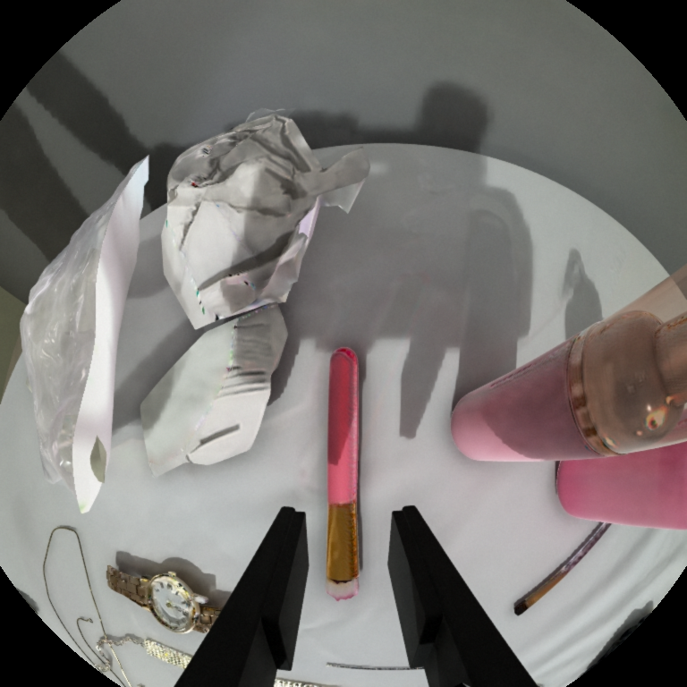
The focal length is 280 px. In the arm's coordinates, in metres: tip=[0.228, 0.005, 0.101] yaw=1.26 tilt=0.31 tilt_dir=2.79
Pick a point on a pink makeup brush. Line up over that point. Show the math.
Pink makeup brush: pixel (345, 521)
Where the gripper would land: (345, 515)
Error right in the picture: about 0.000 m
Error up in the picture: about -0.003 m
Picture right, in the arm's axes = (cos(yaw), sin(yaw)) = (cos(1.26), sin(1.26)) = (0.306, 0.952)
Picture up, in the arm's axes = (-sin(yaw), cos(yaw)) = (-0.952, 0.306)
Move = error right * picture right + error up * picture up = 0.000 * (0.306, 0.952) + (-0.003) * (-0.952, 0.306) = (0.003, -0.001) m
Target = tip + move = (0.228, 0.005) + (0.003, -0.001) = (0.231, 0.004) m
Length of the move = sqrt(0.003^2 + (-0.001)^2) = 0.003 m
Already lined up (within 0.02 m)? 0.003 < 0.02, so yes
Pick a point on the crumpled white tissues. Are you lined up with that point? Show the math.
Crumpled white tissues: pixel (220, 220)
Where the gripper would land: (345, 515)
Error right in the picture: about -0.053 m
Error up in the picture: about 0.112 m
Picture right, in the arm's axes = (cos(yaw), sin(yaw)) = (cos(1.26), sin(1.26)) = (0.306, 0.952)
Picture up, in the arm's axes = (-sin(yaw), cos(yaw)) = (-0.952, 0.306)
Move = error right * picture right + error up * picture up = -0.053 * (0.306, 0.952) + 0.112 * (-0.952, 0.306) = (-0.123, -0.016) m
Target = tip + move = (0.228, 0.005) + (-0.123, -0.016) = (0.105, -0.011) m
Length of the move = sqrt((-0.123)^2 + (-0.016)^2) = 0.124 m
Lined up (within 0.02 m)? 0.124 >= 0.02, so no
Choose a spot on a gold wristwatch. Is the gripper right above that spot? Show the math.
Gold wristwatch: pixel (171, 612)
Where the gripper would land: (345, 515)
Error right in the picture: about -0.085 m
Error up in the picture: about -0.067 m
Picture right, in the arm's axes = (cos(yaw), sin(yaw)) = (cos(1.26), sin(1.26)) = (0.306, 0.952)
Picture up, in the arm's axes = (-sin(yaw), cos(yaw)) = (-0.952, 0.306)
Move = error right * picture right + error up * picture up = -0.085 * (0.306, 0.952) + (-0.067) * (-0.952, 0.306) = (0.038, -0.101) m
Target = tip + move = (0.228, 0.005) + (0.038, -0.101) = (0.266, -0.096) m
Length of the move = sqrt(0.038^2 + (-0.101)^2) = 0.108 m
Lined up (within 0.02 m)? 0.108 >= 0.02, so no
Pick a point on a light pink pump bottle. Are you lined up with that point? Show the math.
Light pink pump bottle: pixel (501, 423)
Where the gripper would land: (345, 515)
Error right in the picture: about 0.049 m
Error up in the picture: about 0.034 m
Picture right, in the arm's axes = (cos(yaw), sin(yaw)) = (cos(1.26), sin(1.26)) = (0.306, 0.952)
Picture up, in the arm's axes = (-sin(yaw), cos(yaw)) = (-0.952, 0.306)
Move = error right * picture right + error up * picture up = 0.049 * (0.306, 0.952) + 0.034 * (-0.952, 0.306) = (-0.017, 0.057) m
Target = tip + move = (0.228, 0.005) + (-0.017, 0.057) = (0.211, 0.062) m
Length of the move = sqrt((-0.017)^2 + 0.057^2) = 0.059 m
Lined up (within 0.02 m)? 0.059 >= 0.02, so no
